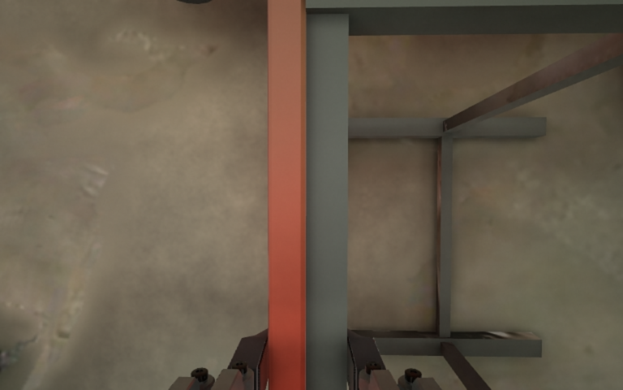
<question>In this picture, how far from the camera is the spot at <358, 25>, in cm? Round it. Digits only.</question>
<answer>15</answer>
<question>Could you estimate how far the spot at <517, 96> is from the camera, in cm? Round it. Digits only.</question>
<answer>30</answer>
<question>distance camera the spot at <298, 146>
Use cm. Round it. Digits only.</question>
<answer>14</answer>
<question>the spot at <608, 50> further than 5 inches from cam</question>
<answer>Yes.</answer>
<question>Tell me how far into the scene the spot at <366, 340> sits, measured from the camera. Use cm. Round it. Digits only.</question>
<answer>15</answer>
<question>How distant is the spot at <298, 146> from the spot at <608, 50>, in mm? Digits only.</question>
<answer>212</answer>
